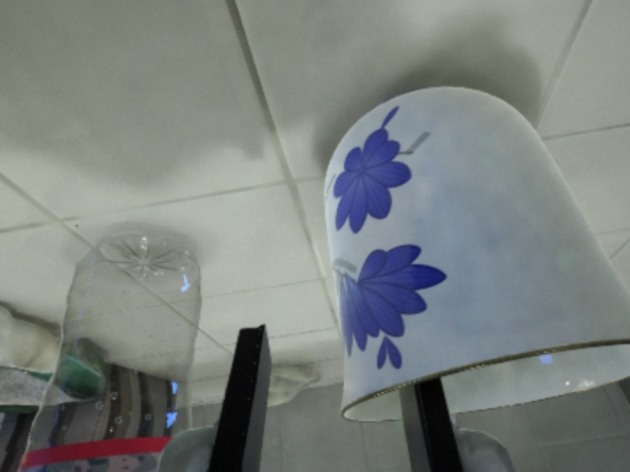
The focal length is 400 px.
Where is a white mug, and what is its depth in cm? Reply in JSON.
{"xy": [434, 192], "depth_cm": 10.7}
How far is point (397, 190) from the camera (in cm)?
11.3
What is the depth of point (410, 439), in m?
0.102
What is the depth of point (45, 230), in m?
0.193
